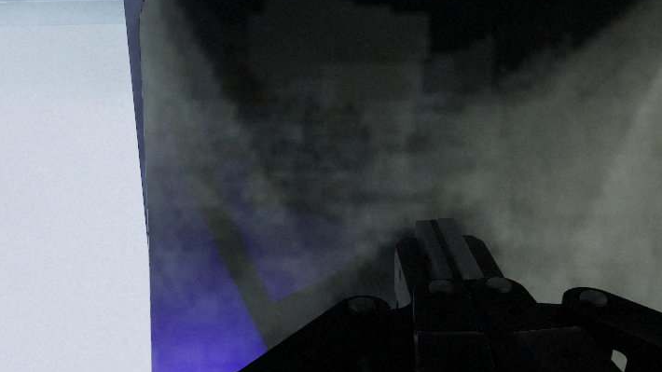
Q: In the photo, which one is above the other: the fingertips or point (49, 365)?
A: the fingertips
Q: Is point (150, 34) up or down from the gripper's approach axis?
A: up
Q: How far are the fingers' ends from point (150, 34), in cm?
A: 10.9 centimetres
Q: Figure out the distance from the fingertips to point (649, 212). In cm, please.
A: 7.1 centimetres
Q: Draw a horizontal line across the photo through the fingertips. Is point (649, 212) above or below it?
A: above
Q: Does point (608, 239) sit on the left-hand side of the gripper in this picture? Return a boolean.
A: false
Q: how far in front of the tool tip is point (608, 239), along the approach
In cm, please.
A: 0.8 centimetres
